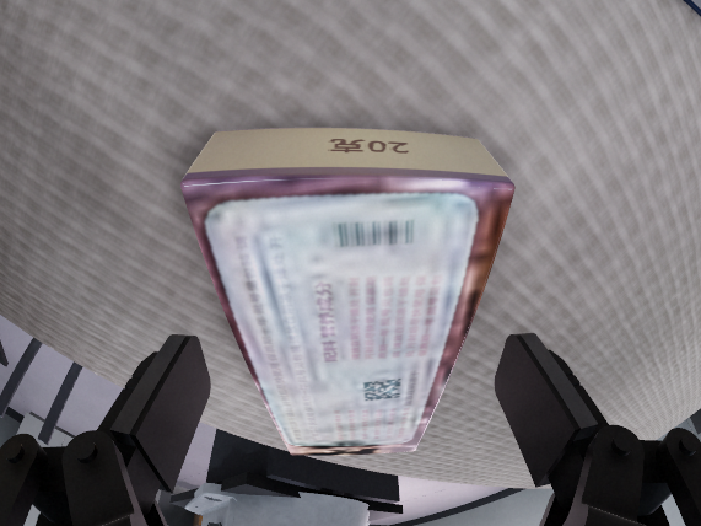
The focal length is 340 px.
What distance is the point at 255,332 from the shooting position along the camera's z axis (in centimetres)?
7.6

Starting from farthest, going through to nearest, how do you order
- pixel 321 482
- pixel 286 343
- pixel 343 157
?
pixel 321 482, pixel 286 343, pixel 343 157

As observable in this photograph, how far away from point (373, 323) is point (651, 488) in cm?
7.3

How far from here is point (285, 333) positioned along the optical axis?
76mm

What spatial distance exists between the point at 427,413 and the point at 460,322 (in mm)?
44

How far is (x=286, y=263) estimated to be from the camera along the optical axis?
6.4 cm

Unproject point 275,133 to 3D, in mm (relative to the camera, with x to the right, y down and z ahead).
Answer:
(-15, -26, 66)

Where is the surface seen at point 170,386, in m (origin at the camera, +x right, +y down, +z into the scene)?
(-0.041, 0.028, 0.067)

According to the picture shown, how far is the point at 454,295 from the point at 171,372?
0.07 metres

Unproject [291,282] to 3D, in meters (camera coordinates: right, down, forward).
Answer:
(-0.011, 0.004, 0.067)

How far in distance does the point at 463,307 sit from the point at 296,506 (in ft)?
0.78

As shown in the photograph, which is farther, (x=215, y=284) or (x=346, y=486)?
(x=346, y=486)

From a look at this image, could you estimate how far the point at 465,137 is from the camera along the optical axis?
0.228 feet

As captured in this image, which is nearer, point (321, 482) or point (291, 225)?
point (291, 225)

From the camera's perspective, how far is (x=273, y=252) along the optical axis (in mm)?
62

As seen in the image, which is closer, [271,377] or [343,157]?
[343,157]

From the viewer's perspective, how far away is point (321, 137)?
65mm

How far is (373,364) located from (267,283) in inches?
1.39

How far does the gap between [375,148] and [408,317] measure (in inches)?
1.42

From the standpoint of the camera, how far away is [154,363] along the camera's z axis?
7.0cm

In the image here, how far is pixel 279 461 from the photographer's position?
223mm

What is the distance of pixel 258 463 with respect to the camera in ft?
0.76

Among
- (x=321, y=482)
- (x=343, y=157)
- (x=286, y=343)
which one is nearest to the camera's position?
(x=343, y=157)
